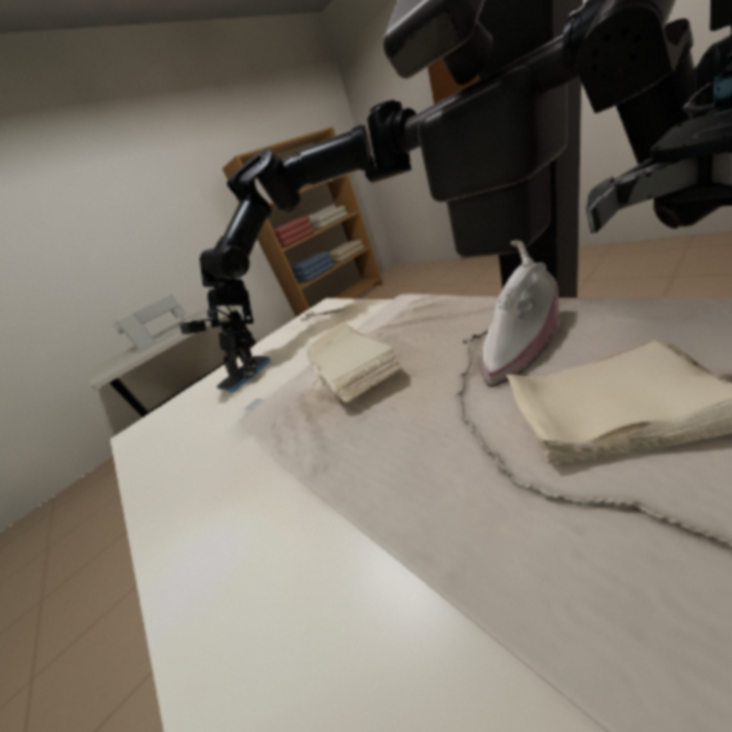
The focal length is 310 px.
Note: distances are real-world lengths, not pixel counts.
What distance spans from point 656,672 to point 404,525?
8.18 inches

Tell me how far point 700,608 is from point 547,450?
0.496 feet

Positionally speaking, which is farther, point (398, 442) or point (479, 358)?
point (479, 358)

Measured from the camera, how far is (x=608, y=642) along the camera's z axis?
22.7 cm

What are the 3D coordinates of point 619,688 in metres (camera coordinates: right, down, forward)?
(0.170, 0.218, 0.208)

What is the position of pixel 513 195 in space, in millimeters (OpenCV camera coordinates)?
(288, -333, 627)

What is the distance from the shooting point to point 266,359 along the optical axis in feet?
2.813

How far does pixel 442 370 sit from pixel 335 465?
25.7 centimetres

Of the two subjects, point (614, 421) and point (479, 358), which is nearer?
point (614, 421)

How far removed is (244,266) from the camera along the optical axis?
767 mm

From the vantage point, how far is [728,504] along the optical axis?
10.80 inches

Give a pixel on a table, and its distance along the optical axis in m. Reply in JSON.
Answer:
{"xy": [114, 372], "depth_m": 2.039}

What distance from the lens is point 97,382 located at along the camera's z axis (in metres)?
1.974

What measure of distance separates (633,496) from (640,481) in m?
0.021

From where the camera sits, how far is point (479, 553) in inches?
11.88

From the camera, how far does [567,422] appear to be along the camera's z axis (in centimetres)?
36.0

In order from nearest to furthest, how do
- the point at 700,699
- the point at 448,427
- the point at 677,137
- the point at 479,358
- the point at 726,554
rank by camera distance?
the point at 700,699, the point at 726,554, the point at 677,137, the point at 448,427, the point at 479,358

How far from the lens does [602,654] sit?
0.732 feet
